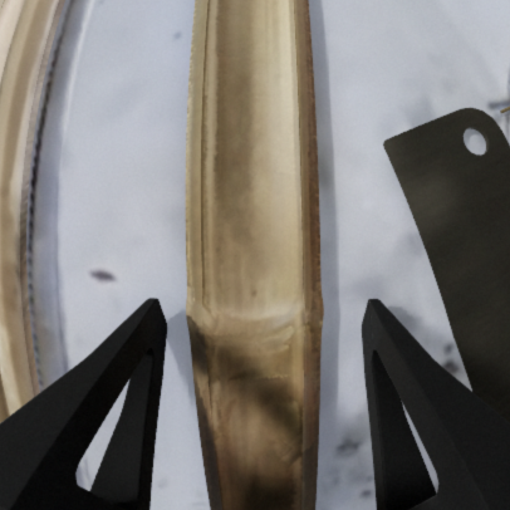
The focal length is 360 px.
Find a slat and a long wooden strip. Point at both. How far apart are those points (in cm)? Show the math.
Slat: pixel (10, 329), depth ≈ 10.6 cm
Long wooden strip: pixel (236, 42), depth ≈ 10.2 cm
Gap across the image ≈ 13.1 cm
Depth gap = 10.6 − 10.2 = 0.4 cm
Distance = √(gap across the image² + depth gap²) = √(13.1² + 0.4²) = 13.1 cm
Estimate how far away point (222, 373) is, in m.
0.105
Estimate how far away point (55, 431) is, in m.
0.050
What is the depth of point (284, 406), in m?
0.106
